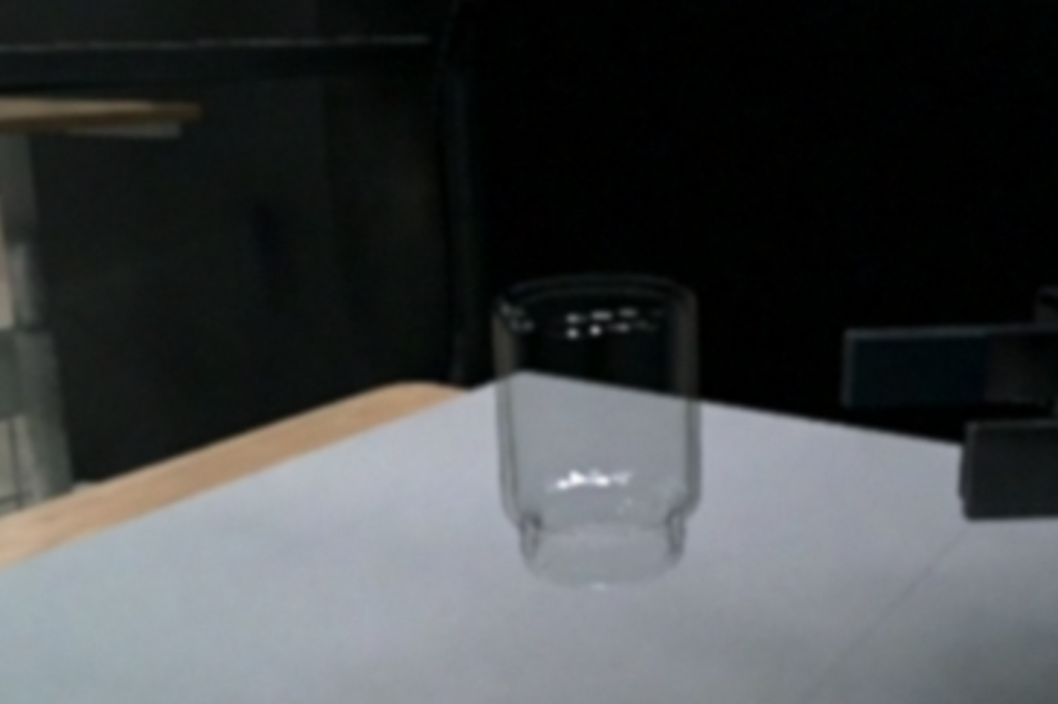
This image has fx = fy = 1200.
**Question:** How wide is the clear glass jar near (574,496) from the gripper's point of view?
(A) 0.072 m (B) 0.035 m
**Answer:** A

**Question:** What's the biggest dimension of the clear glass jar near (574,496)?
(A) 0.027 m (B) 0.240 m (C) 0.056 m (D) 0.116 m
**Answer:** D

